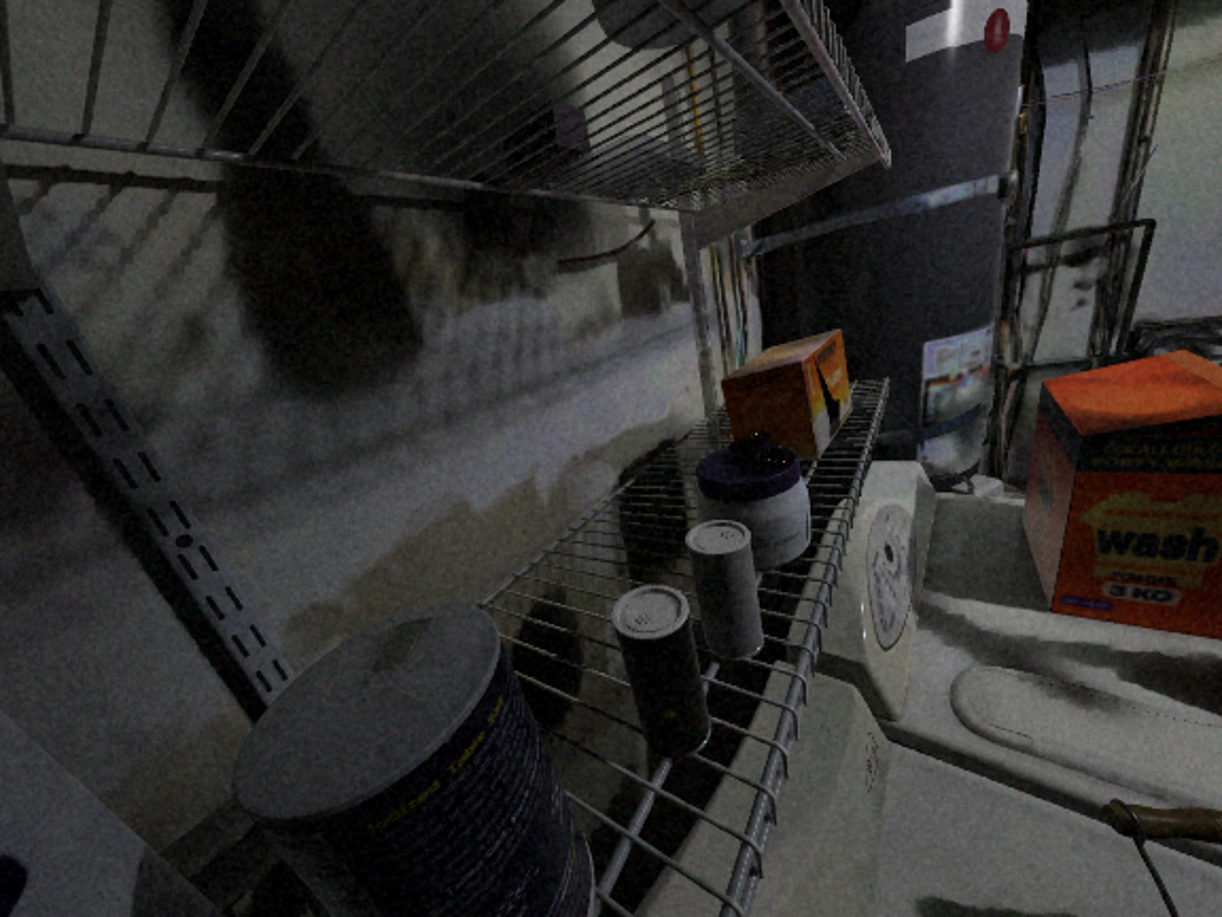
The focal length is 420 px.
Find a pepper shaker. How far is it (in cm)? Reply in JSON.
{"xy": [665, 642], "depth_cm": 20.7}
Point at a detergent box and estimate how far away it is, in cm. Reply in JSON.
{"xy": [1114, 525], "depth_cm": 54.0}
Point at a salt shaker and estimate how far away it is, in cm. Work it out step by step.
Position in the image: (724, 591)
Opposite edges: (715, 520), (733, 660)
Apparent span = sqrt((733 - 715)^2 + (660 - 520)^2) = 141 px
True span ≈ 9.6 cm
Depth = focal length * true span / apparent span = 420 * 9.6 / 141 = 28.6 cm
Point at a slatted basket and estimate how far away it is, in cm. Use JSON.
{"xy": [1157, 820], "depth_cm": 29.1}
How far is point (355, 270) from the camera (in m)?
0.351
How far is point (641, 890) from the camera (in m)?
0.791
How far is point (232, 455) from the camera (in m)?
0.291
